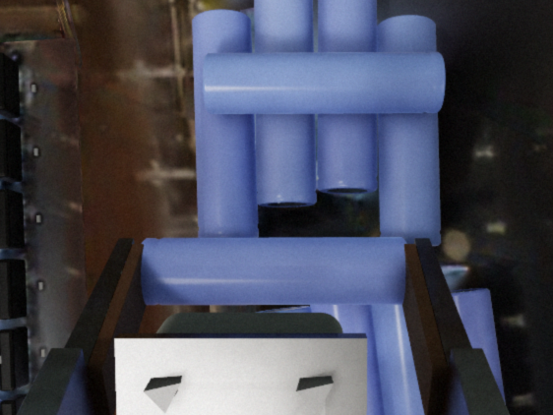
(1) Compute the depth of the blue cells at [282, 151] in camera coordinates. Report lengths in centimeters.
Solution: 21 centimeters
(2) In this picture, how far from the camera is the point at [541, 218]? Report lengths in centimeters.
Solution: 23 centimeters
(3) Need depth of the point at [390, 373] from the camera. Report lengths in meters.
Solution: 0.21 meters
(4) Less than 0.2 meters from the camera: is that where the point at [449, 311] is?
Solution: Yes
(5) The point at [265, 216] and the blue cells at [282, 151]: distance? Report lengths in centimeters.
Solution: 3 centimeters
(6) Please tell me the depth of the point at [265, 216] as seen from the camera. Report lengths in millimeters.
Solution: 230 millimeters
